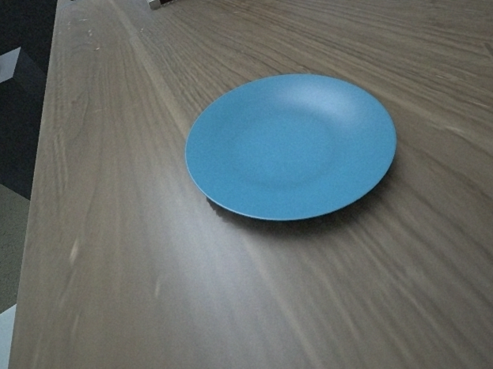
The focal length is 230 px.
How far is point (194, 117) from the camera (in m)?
0.16
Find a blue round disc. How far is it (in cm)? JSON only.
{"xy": [291, 125], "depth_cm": 12.6}
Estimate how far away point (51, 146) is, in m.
0.18
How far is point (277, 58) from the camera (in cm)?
17.8
